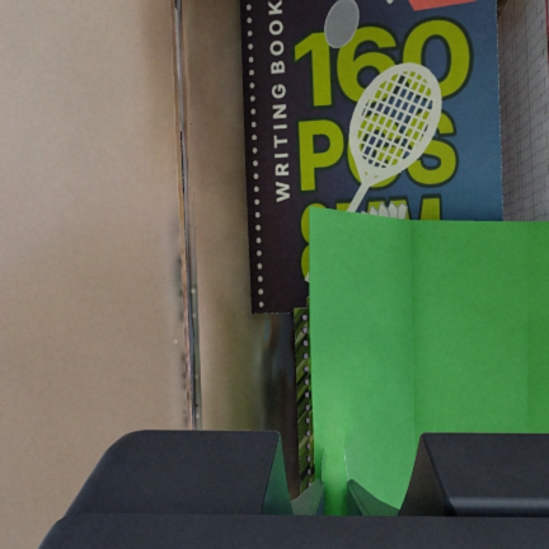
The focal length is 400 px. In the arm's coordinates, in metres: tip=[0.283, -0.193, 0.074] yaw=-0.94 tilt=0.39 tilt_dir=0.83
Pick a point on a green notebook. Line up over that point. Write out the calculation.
Green notebook: at (304, 478)
Where the gripper would land: (343, 409)
Error right in the image ≈ -0.023 m
Error up in the image ≈ -0.044 m
Image right, in the arm's axes = (cos(yaw), sin(yaw)) = (cos(-0.94), sin(-0.94)) = (0.590, -0.808)
Image up, in the arm's axes = (-sin(yaw), cos(yaw)) = (0.808, 0.590)
Move = error right × image right + error up × image up = -0.023 × (0.590, -0.808) + (-0.044) × (0.808, 0.590) = (-0.049, -0.007) m
Goal = tip + move = (0.283, -0.193) + (-0.049, -0.007) = (0.234, -0.200) m
Distance to move = √((-0.049)² + (-0.007)²) = 0.049 m
Lined up before moving (within 0.02 m)? 0.049 ≥ 0.02, so no
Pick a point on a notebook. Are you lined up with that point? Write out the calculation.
Notebook: at (548, 94)
Where the gripper would land: (343, 409)
Error right in the image ≈ 0.113 m
Error up in the image ≈ 0.176 m
Image right, in the arm's axes = (cos(yaw), sin(yaw)) = (cos(-0.94), sin(-0.94)) = (0.590, -0.808)
Image up, in the arm's axes = (-sin(yaw), cos(yaw)) = (0.808, 0.590)
Move = error right × image right + error up × image up = 0.113 × (0.590, -0.808) + 0.176 × (0.808, 0.590) = (0.209, 0.013) m
Goal = tip + move = (0.283, -0.193) + (0.209, 0.013) = (0.492, -0.180) m
Distance to move = √(0.209² + 0.013²) = 0.209 m
Lined up (within 0.02 m)? 0.209 ≥ 0.02, so no
